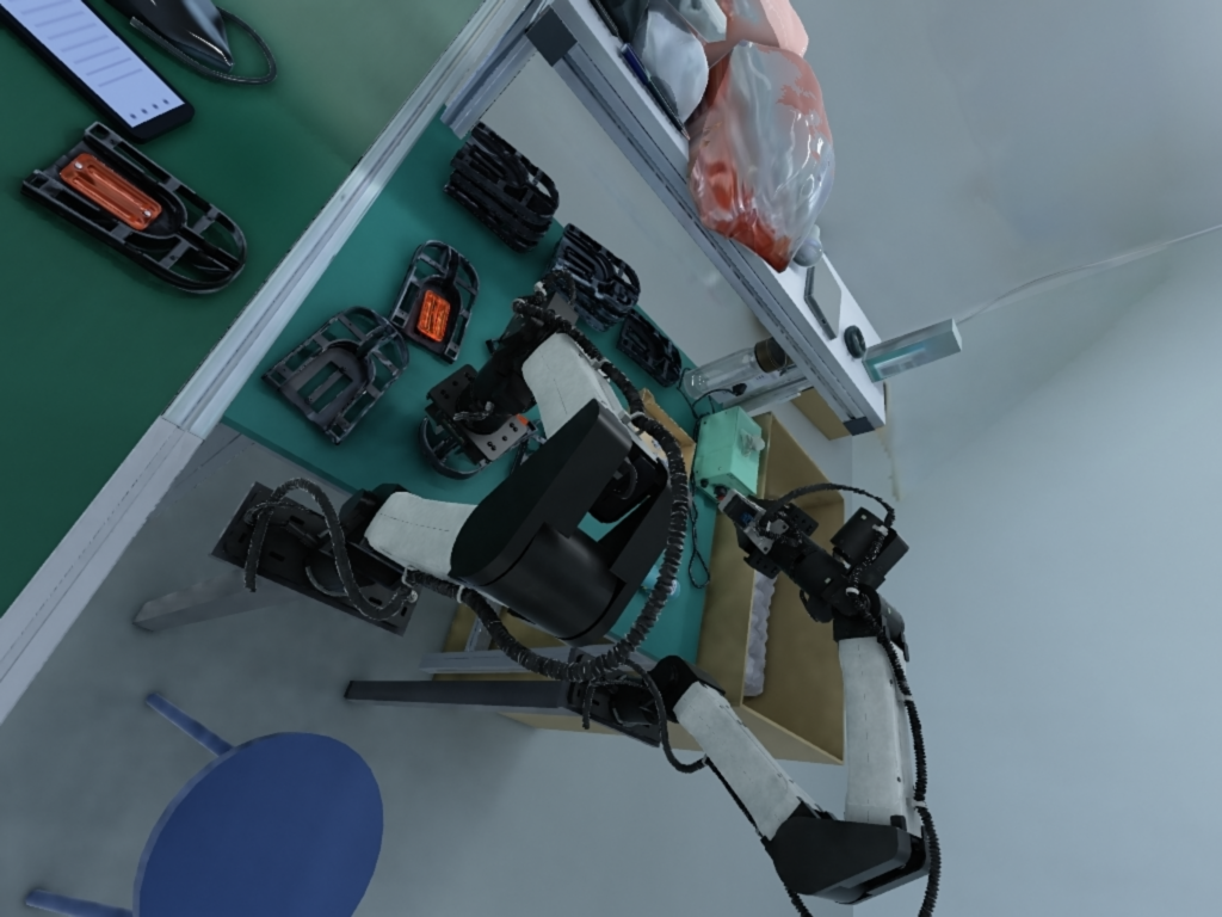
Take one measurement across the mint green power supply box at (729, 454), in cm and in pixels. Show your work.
Real size ≈ 12.3 cm
Opposite edges: (695, 451), (758, 457)
Apparent size = √((758 - 695)² + (457 - 451)²) = 63 px
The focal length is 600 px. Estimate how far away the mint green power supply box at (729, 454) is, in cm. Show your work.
Depth = focal length × real size / apparent size = 600 × 12.3 / 63 = 117.1 cm
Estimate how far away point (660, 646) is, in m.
0.993
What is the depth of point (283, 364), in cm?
63.6
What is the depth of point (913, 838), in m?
0.566
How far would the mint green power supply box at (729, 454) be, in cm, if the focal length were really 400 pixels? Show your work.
Depth = focal length × real size / apparent size = 400 × 12.3 / 63 = 78.1 cm
